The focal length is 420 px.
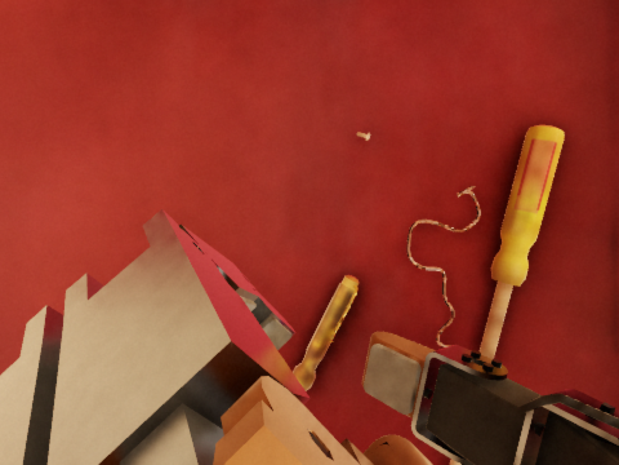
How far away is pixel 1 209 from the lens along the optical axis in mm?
251

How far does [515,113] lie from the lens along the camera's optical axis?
241 millimetres

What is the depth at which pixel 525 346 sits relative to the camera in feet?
0.827

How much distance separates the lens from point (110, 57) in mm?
243

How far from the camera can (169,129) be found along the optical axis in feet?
0.805

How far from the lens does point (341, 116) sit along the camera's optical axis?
0.243m

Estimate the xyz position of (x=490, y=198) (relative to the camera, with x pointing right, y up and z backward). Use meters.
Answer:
(0.107, 0.020, -0.245)

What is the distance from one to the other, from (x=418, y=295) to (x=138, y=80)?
20.6 centimetres

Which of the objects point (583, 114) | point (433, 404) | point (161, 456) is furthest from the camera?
point (583, 114)

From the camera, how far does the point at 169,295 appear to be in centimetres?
7.5

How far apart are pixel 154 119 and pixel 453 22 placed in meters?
0.180

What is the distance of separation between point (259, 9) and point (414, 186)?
5.29 inches

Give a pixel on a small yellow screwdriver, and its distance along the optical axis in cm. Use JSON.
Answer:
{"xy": [317, 354], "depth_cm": 24.4}

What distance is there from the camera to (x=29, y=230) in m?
0.252

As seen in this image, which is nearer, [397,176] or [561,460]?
[561,460]

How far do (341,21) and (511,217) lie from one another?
0.481ft

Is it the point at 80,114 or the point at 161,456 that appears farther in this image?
the point at 80,114

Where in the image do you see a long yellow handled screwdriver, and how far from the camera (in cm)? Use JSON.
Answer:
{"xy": [526, 220], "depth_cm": 22.7}

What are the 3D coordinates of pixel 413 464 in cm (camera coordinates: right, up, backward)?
(1.8, -4.0, -7.2)
